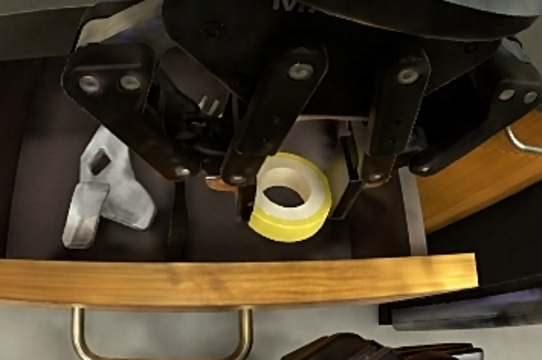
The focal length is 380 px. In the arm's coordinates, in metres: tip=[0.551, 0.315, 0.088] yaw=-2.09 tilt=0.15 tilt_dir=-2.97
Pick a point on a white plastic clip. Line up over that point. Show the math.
White plastic clip: at (101, 194)
Going straight down, the gripper lands at: (253, 242)
Error right in the image ≈ -0.106 m
Error up in the image ≈ 0.029 m
Image right, in the arm's axes = (cos(yaw), sin(yaw)) = (cos(-2.09), sin(-2.09)) = (-0.496, -0.868)
Image up, in the arm's axes = (-sin(yaw), cos(yaw)) = (0.868, -0.496)
Move = error right × image right + error up × image up = -0.106 × (-0.496, -0.868) + 0.029 × (0.868, -0.496) = (0.078, 0.078) m
New position = tip + move = (0.551, 0.315) + (0.078, 0.078) = (0.629, 0.393) m
Length of the move = √(0.078² + 0.078²) = 0.110 m
Lined up already (within 0.02 m)? 0.110 ≥ 0.02, so no
